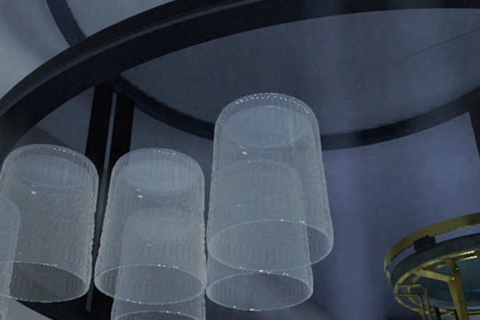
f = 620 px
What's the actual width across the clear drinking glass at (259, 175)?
I'd estimate 2.8 in.
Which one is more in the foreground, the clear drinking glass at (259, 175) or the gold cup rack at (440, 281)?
That's the clear drinking glass.
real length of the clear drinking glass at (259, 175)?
around 4.7 in
